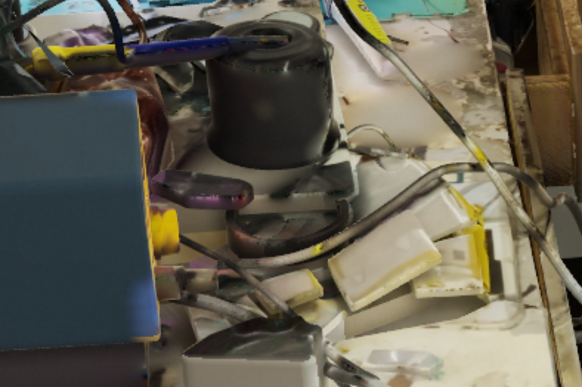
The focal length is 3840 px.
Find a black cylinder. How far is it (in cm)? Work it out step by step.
Pixel: (287, 81)
Opposite edges: (271, 19), (274, 169)
Size in the image = √((274 − 271)² + (169 − 19)²) = 150 px
Physical size ≈ 9.1 cm
Distance = focal length × physical size / size in the image = 3840 × 9.1 / 150 = 233.0 cm
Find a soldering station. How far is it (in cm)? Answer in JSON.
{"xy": [16, 276], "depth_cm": 203.3}
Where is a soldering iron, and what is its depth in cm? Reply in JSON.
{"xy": [87, 55], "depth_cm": 218.8}
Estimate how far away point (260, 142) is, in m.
2.196
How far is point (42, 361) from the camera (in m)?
2.062
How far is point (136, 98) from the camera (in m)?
2.097
